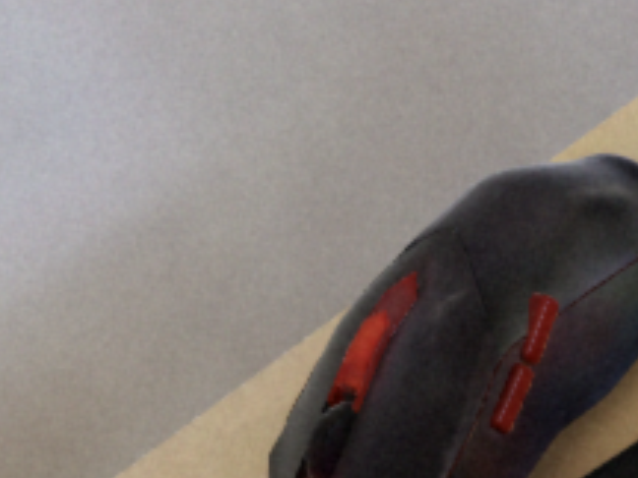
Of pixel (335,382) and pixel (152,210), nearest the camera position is pixel (335,382).
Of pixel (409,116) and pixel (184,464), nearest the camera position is pixel (184,464).
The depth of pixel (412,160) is 73.2 cm.
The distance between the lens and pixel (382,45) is 70.7 cm.
